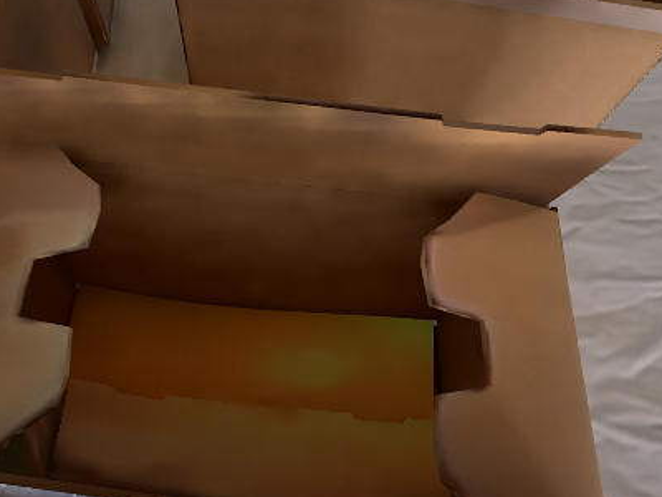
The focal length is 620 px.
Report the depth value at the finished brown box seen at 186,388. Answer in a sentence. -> The estimated depth of the finished brown box seen at 186,388 from the camera is 30.0 centimetres.
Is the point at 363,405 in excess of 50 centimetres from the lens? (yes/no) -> no
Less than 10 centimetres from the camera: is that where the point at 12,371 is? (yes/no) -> no
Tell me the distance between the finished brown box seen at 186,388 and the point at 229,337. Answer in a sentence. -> The 3D distance between the finished brown box seen at 186,388 and the point at 229,337 comes to 3.3 centimetres.
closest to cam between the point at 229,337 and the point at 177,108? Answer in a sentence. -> Of the point at 229,337 and the point at 177,108, the shallower in depth is the point at 177,108.
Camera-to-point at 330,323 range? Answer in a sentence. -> Measured from the camera, the point at 330,323 is 32.0 centimetres away.
